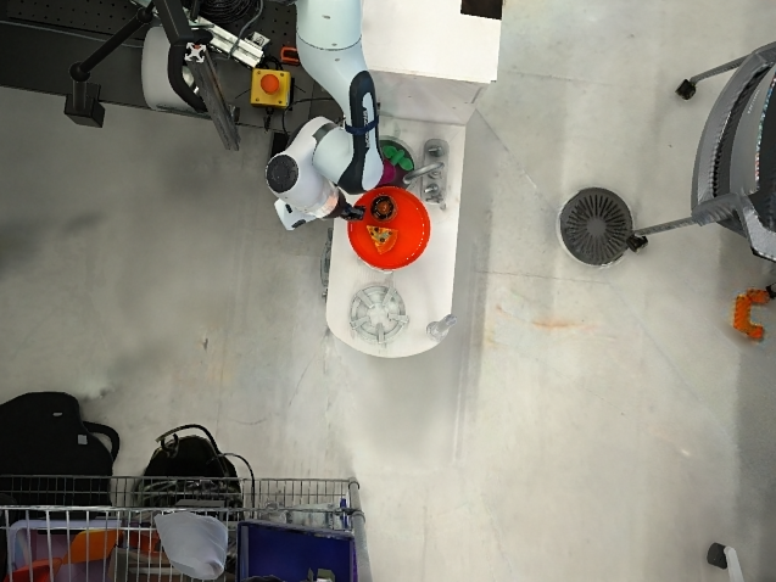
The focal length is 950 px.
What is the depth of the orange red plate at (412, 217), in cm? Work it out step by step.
Real size ~ 18.3 cm
Opposite edges: (389, 186), (389, 269)
Apparent size = 269 - 186 = 83 px
Distance from the camera = focal length * real size / apparent size = 950 * 18.3 / 83 = 209.5 cm
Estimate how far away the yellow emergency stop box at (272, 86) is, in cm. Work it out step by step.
Real size ~ 9.1 cm
Opposite edges: (270, 114), (274, 70)
Apparent size = sqrt((274 - 270)**2 + (114 - 70)**2) = 44 px
Distance from the camera = focal length * real size / apparent size = 950 * 9.1 / 44 = 196.5 cm
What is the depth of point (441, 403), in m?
2.74
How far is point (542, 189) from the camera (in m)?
2.82
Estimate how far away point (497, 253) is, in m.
2.79
